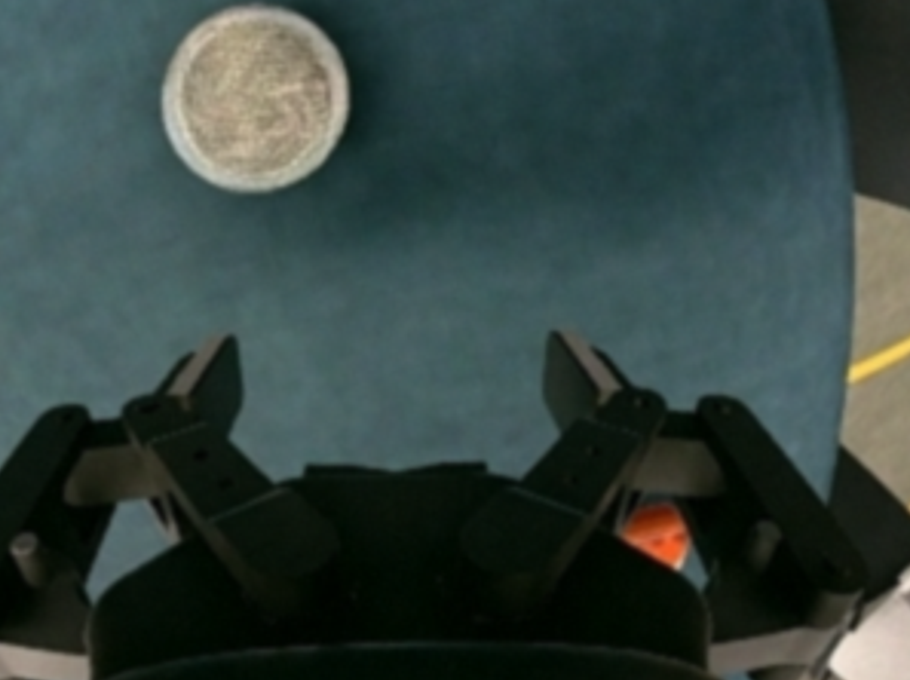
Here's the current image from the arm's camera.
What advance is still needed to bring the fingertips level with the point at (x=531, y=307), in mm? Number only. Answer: 64
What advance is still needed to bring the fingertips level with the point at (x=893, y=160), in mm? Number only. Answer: 100
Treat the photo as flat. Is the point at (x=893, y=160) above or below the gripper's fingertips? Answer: above
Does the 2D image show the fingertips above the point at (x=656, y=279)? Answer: no
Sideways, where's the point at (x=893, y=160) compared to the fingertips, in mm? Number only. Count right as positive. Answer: 306
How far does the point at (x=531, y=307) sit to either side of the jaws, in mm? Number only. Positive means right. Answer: 57
